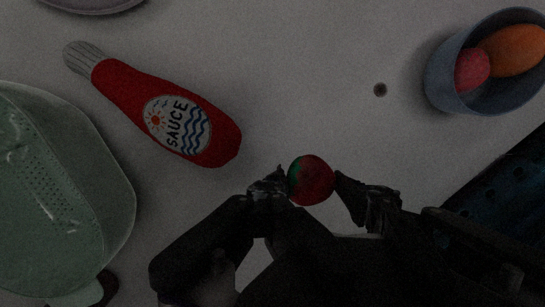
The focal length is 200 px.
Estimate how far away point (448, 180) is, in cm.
30.5
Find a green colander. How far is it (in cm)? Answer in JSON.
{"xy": [36, 252], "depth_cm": 27.5}
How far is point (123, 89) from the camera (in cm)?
21.7
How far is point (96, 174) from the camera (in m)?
0.231
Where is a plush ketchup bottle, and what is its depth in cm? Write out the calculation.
Pixel: (169, 118)
Edges: (65, 63), (238, 150)
Size in pixels = √((238 − 65)² + (150 − 63)²) = 194 px
True size ≈ 22.3 cm
Distance = focal length × true size / size in pixels = 200 × 22.3 / 194 = 23.0 cm
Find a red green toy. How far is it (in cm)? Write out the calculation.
Pixel: (308, 190)
Edges: (308, 154), (314, 204)
Size in pixels = √((314 − 308)² + (204 − 154)²) = 50 px
True size ≈ 4.3 cm
Distance = focal length × true size / size in pixels = 200 × 4.3 / 50 = 17.2 cm
